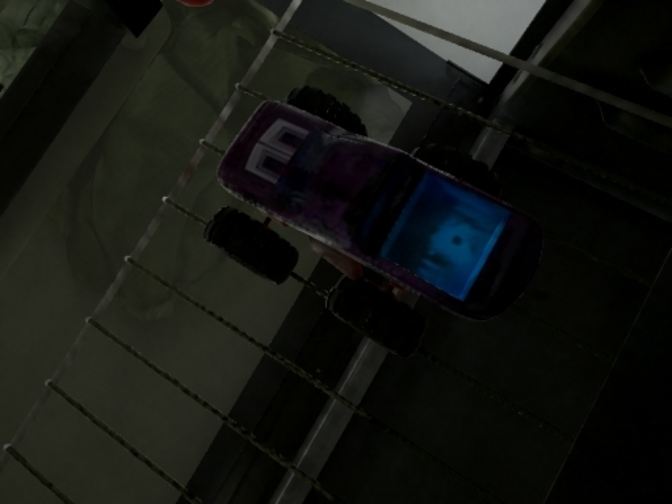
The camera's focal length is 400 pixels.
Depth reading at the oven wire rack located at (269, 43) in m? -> about 0.146 metres
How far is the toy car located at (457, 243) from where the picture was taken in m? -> about 0.083 metres
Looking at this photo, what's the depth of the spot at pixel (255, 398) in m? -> about 0.173 metres
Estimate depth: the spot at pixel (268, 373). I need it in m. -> about 0.174 metres
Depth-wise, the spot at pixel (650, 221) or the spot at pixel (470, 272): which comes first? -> the spot at pixel (470, 272)
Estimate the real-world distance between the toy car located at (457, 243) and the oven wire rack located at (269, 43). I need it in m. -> about 0.108 metres
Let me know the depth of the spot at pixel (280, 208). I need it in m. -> about 0.088 metres
